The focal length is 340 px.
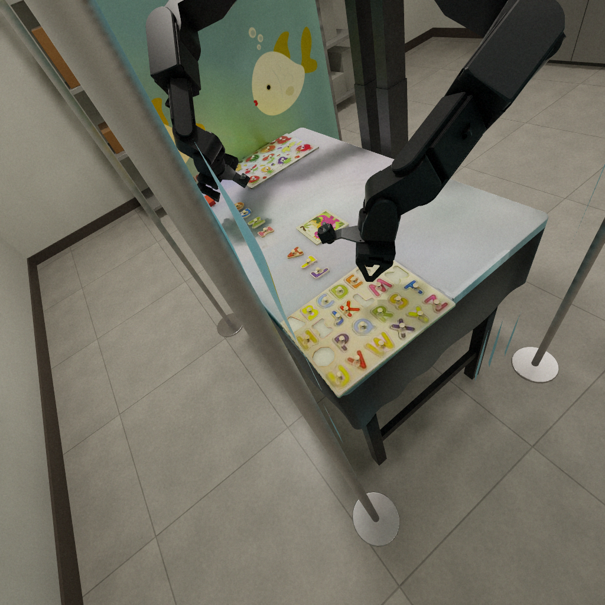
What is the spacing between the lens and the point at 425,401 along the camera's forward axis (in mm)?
1112

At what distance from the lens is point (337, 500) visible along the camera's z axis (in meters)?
1.150

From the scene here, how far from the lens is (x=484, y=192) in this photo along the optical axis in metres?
0.832

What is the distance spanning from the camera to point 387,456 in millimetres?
1196

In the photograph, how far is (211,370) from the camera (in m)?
1.629

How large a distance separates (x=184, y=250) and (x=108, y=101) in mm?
2327

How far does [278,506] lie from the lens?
3.887 feet

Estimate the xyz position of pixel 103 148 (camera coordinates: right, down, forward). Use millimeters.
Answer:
(-619, -480, 1053)

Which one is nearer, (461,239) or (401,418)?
(461,239)

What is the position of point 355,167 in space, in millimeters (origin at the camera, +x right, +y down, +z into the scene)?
(167, -422, 1056)

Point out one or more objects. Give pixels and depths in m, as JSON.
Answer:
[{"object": "wooden fruit peg board", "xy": [260, 165], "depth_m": 1.216}, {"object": "wooden alphabet peg board", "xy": [321, 351], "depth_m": 0.659}]

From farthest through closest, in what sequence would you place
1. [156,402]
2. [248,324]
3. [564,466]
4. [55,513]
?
[156,402] > [55,513] > [564,466] > [248,324]

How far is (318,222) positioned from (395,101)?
42.8 cm

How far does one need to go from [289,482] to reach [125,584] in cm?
63.9

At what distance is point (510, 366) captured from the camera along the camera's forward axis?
4.211ft

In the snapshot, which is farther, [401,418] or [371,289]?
[401,418]

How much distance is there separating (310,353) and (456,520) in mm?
820

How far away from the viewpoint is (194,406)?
1529mm
